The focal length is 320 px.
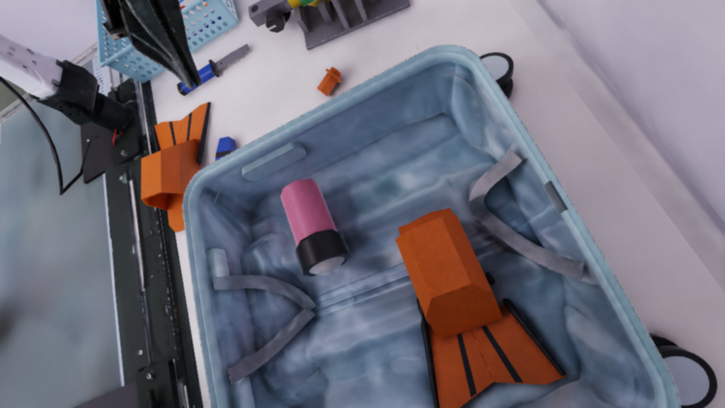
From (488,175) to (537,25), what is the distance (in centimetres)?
26.6

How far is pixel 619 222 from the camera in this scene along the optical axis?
381mm

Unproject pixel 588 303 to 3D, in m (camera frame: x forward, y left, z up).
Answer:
(0.311, -0.219, -0.096)

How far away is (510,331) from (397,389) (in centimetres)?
15.6

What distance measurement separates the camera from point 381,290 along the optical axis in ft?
1.432

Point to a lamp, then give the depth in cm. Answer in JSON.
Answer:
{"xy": [318, 236], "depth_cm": 40.7}

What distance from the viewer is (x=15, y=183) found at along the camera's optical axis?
2.603ft

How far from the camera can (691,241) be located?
356 mm

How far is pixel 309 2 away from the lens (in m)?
0.508

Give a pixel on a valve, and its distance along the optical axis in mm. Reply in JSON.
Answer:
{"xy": [268, 16], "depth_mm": 557}

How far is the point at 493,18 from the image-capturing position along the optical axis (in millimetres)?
494

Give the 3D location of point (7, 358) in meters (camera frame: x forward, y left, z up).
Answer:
(0.659, 0.729, -0.316)

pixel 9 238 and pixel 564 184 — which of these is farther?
pixel 9 238

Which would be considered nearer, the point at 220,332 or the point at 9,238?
the point at 220,332

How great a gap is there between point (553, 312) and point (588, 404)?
92 mm

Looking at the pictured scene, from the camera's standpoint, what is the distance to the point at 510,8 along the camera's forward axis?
0.489m

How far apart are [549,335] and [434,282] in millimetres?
148

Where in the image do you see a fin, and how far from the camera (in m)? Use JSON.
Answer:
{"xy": [464, 296], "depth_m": 0.343}

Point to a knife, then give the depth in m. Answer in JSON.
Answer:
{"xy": [207, 70], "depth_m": 0.642}

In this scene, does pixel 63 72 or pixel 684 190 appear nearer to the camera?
pixel 684 190

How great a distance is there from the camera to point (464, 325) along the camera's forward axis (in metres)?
0.373
